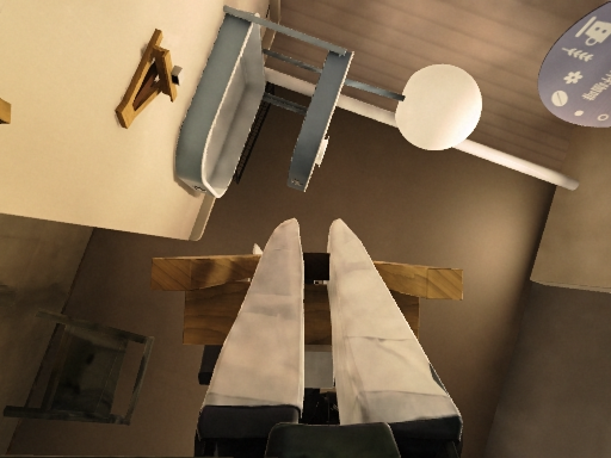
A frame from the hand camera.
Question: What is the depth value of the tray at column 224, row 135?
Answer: Somewhere near 102.7 cm.

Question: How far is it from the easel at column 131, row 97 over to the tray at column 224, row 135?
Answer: Straight line: 54.6 cm.

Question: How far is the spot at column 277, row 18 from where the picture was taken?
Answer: It's about 108.8 cm away.

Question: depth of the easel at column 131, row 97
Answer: The easel at column 131, row 97 sits about 48.7 cm away.

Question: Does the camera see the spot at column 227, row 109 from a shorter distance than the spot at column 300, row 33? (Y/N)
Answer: N

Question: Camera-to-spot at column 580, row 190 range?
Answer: Its depth is about 103.4 cm.

